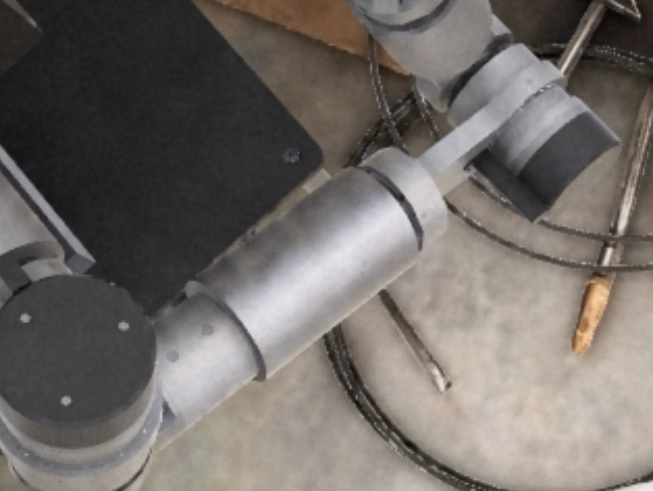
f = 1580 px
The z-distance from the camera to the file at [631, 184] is 54.7 inches.
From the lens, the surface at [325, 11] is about 58.1 inches away.
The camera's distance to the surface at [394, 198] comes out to 33.6 inches.
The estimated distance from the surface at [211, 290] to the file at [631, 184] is 26.0 inches.
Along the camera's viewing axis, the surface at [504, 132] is 35.4 inches out.
